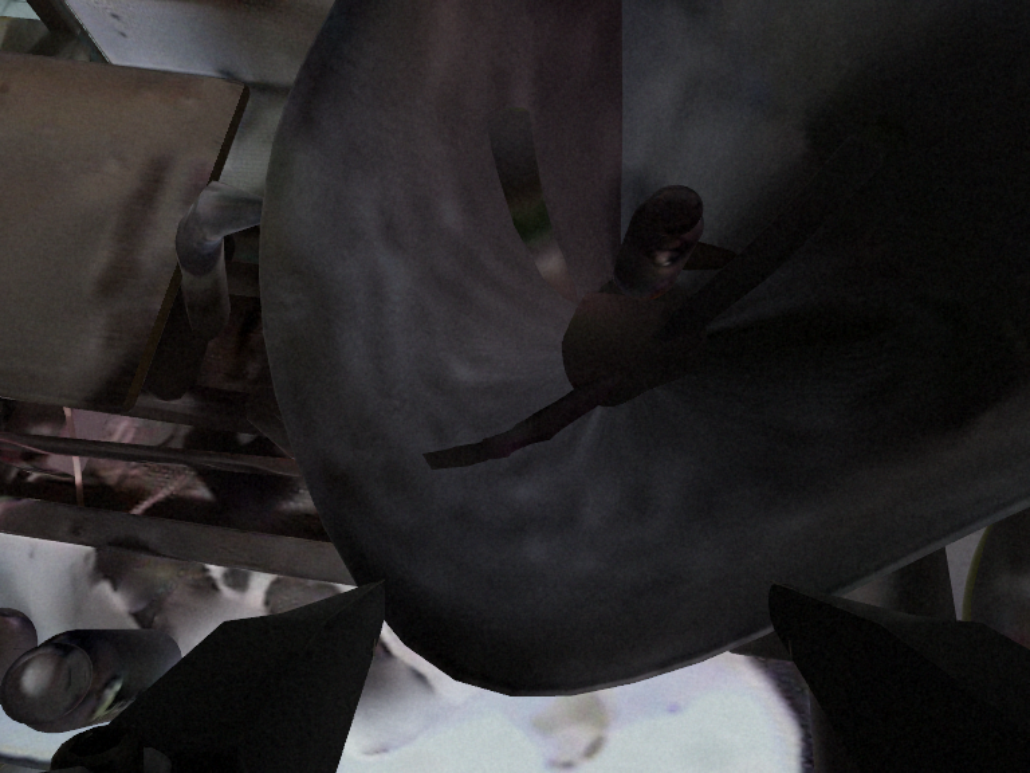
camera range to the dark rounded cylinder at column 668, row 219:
25.5 centimetres
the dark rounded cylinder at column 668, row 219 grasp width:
2.9 centimetres
